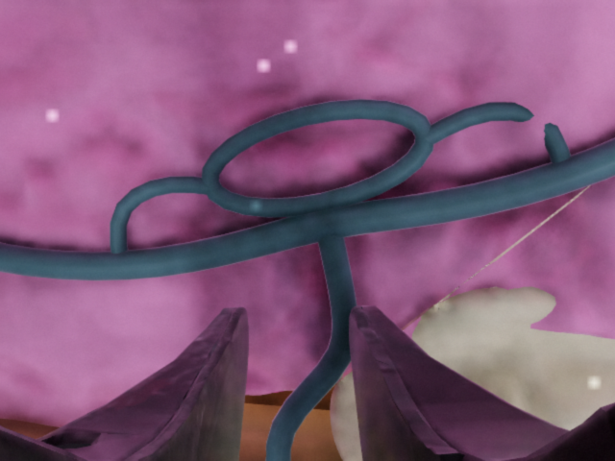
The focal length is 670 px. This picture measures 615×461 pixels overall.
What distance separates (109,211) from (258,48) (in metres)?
0.055

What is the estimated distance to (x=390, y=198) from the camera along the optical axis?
0.149 metres

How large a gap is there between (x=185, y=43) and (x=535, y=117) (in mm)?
77

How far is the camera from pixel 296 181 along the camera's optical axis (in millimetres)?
159

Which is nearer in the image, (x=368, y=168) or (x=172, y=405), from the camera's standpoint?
(x=172, y=405)

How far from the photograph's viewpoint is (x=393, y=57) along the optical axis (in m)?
0.147

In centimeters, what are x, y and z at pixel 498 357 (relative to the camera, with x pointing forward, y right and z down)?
(15.9, 4.5, 3.0)

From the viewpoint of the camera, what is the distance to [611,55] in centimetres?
13.7

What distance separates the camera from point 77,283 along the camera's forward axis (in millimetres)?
169

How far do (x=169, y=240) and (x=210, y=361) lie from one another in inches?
2.50

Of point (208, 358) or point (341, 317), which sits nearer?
point (208, 358)

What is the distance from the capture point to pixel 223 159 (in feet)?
0.506

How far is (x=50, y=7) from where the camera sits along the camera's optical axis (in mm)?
146

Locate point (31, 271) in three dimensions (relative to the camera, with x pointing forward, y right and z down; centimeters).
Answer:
(16.4, -6.8, 1.0)

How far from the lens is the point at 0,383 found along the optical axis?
0.183m

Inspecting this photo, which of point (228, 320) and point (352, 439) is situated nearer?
point (228, 320)

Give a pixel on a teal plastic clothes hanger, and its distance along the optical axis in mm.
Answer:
[329, 227], 149 mm

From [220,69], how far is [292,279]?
52 mm
